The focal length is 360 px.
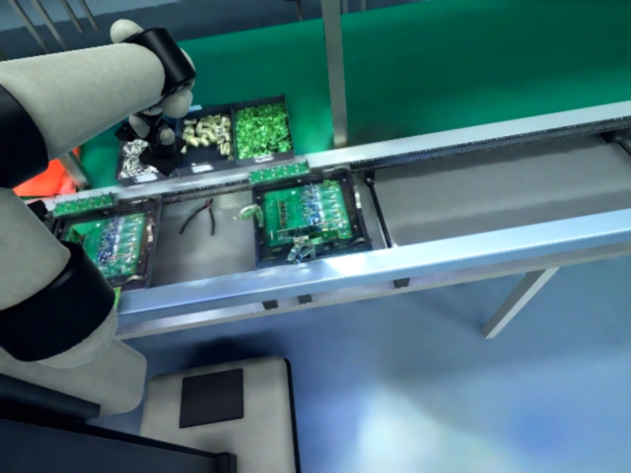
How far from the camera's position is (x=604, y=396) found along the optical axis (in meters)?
1.218

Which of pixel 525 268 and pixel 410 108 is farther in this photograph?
pixel 410 108

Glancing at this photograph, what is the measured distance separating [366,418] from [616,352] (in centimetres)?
94.0

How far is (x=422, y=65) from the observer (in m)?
1.125

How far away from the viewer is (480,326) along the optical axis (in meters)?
1.391

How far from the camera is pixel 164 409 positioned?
1130mm

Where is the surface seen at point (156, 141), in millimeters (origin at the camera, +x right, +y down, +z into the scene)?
(-325, -194, 729)

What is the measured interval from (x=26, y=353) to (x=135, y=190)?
2.539ft

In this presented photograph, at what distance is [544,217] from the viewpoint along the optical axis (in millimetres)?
958

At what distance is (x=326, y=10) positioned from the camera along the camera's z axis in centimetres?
78.8

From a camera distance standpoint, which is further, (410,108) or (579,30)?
(579,30)

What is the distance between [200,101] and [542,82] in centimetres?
104.5

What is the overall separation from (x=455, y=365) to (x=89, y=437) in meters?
1.188

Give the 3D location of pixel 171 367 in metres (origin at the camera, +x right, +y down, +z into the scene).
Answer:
(-0.572, 0.517, 1.414)

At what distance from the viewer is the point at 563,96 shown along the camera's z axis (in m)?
1.046

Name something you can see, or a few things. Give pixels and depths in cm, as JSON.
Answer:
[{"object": "black fixture", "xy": [286, 254], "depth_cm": 84.4}, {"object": "green strip board", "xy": [302, 168], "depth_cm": 95.6}]

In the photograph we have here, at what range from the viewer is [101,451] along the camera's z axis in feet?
1.686

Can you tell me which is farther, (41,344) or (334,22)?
(334,22)
